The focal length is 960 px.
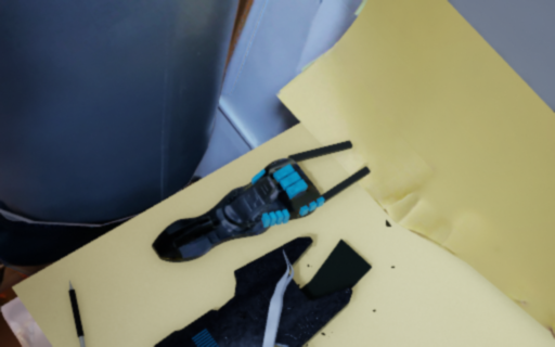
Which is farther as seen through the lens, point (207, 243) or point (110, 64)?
point (110, 64)

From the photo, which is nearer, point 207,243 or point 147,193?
point 207,243

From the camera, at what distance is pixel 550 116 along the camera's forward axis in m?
0.876

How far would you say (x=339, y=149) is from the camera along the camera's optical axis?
106.3 cm

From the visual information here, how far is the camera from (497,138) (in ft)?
3.130

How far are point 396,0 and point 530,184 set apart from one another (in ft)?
0.757

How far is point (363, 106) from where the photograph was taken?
1.077 metres

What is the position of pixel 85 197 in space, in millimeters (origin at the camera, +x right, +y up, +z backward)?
(-231, -29, -1149)

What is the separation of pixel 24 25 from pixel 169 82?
0.187 meters

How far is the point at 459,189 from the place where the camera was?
3.361 feet

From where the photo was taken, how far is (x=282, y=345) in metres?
0.940

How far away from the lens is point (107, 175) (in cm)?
114.4

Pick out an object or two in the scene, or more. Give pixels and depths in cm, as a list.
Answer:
- curved silver tweezers (278,298): 94.8 cm

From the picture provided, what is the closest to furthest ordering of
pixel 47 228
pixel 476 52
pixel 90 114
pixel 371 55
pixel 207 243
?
pixel 476 52, pixel 207 243, pixel 371 55, pixel 90 114, pixel 47 228

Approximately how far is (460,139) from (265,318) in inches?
10.87

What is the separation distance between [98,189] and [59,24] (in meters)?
0.204

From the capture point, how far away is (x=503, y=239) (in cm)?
100.4

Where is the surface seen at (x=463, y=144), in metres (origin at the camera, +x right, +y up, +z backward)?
(0.194, 0.030, -1.000)
